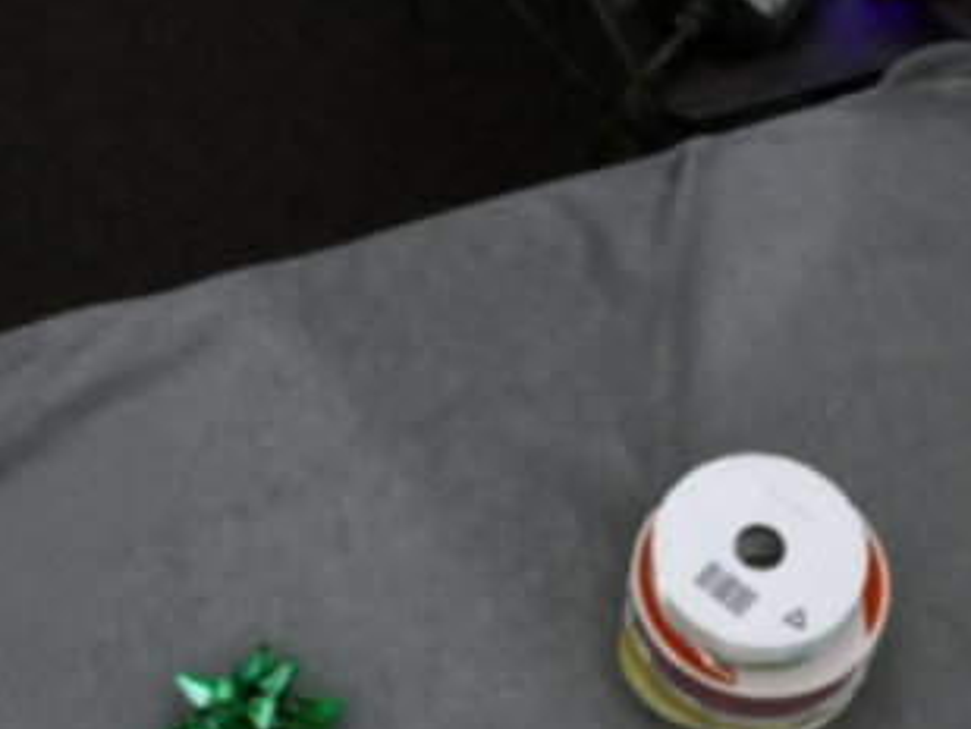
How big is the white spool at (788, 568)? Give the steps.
Actual size ~ 8.2 cm
Edges: (650, 568), (867, 568)
Apparent size = 867 - 650 = 217 px
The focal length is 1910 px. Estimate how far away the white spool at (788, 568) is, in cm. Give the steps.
Depth = focal length * actual size / apparent size = 1910 * 8.2 / 217 = 72.2 cm
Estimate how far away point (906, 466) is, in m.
0.828
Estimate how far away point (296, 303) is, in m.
0.879
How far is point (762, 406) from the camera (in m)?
0.847
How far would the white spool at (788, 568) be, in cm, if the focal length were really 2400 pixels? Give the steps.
Depth = focal length * actual size / apparent size = 2400 * 8.2 / 217 = 90.7 cm
